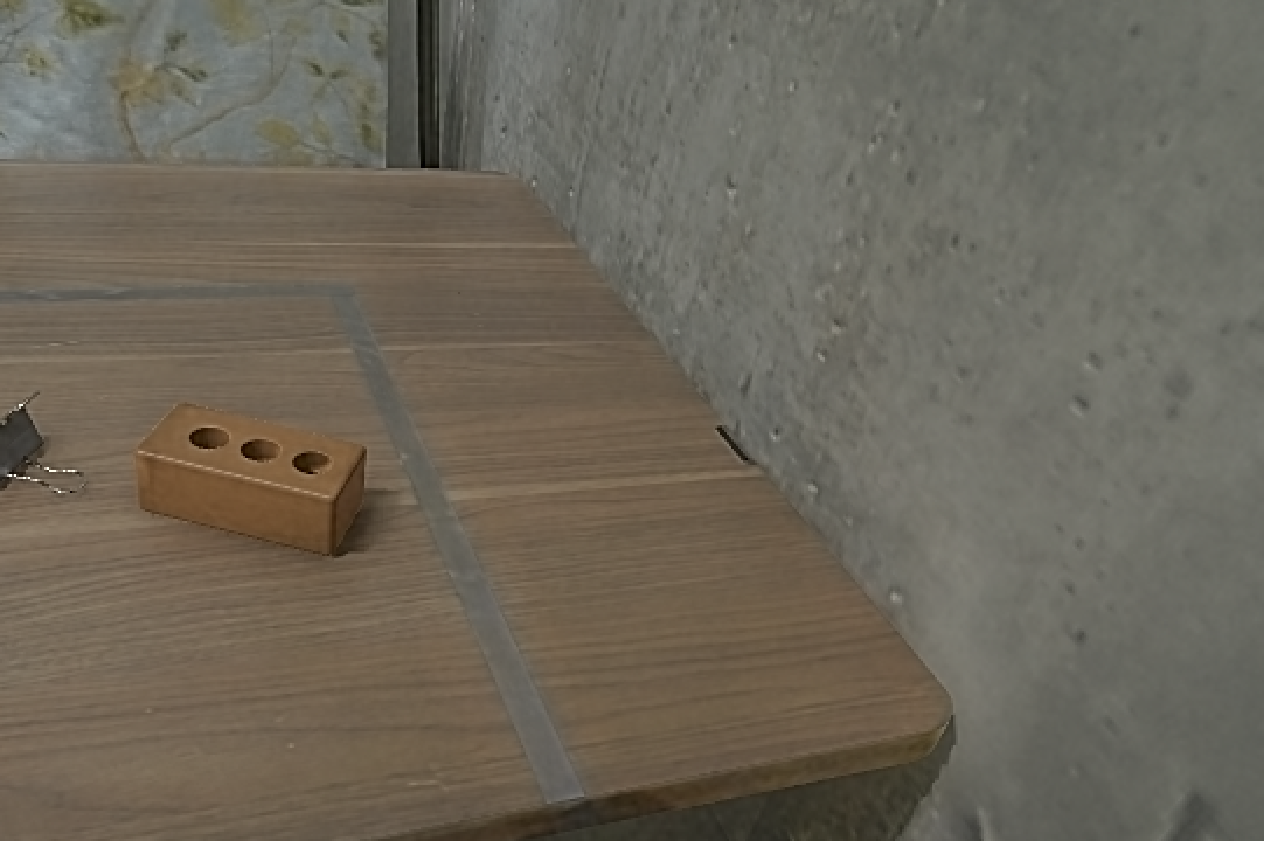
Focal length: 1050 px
The straight-line distance between the binder clip at 10,449 and the brown block at 171,473 is 10.1 cm.
Edge to edge, the brown block spans 6.4 cm.
Judging from the image, the brown block is about 12.0 cm long.
Measured from the camera, the brown block is 54.1 cm away.
